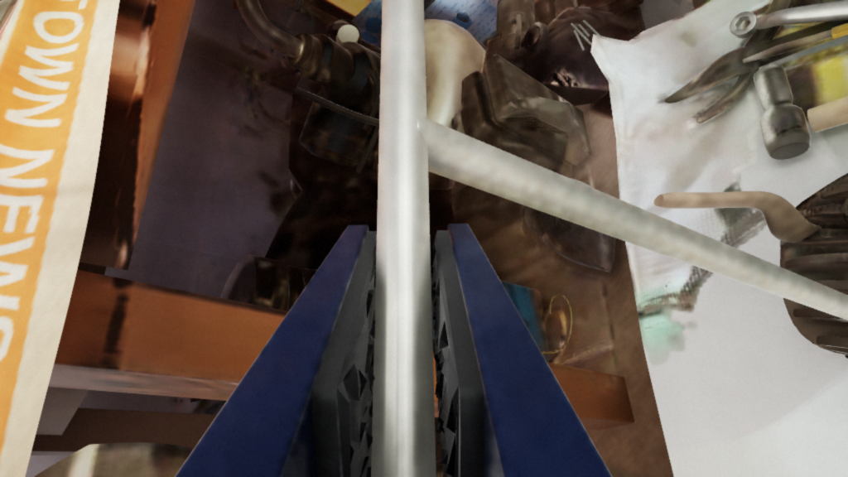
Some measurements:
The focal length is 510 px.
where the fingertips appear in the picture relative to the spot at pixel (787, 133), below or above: below
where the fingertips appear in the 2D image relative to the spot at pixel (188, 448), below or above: above
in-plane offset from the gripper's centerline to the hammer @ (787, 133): right 29.4 centimetres; up 0.3 centimetres
